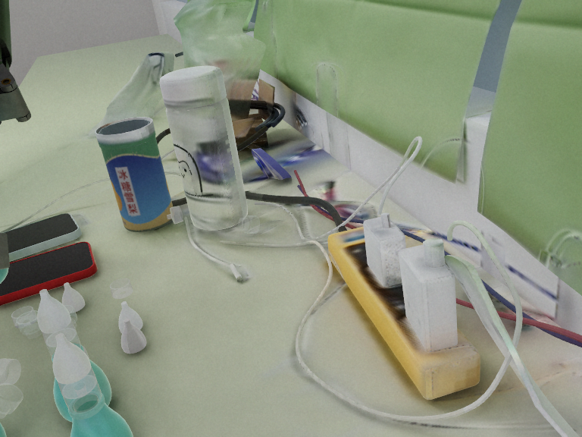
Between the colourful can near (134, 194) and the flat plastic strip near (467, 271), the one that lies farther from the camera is the colourful can.
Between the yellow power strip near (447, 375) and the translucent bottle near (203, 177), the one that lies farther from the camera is the translucent bottle.
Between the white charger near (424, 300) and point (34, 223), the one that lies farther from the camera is point (34, 223).
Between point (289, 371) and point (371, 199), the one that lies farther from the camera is point (371, 199).
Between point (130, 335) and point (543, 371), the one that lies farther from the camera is point (130, 335).
